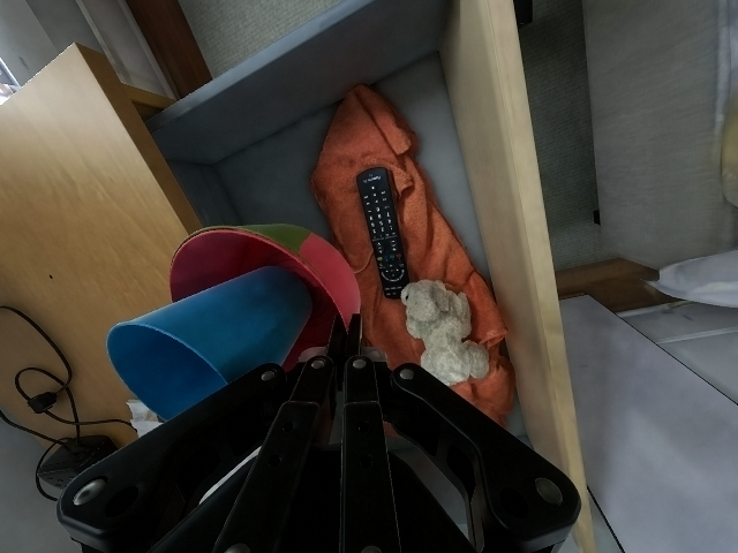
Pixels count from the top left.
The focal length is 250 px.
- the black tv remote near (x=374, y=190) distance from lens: 0.374 m
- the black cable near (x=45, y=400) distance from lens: 0.339 m
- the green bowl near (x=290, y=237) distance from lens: 0.131 m
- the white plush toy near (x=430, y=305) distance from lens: 0.360 m
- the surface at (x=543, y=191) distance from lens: 0.814 m
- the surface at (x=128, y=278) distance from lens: 0.261 m
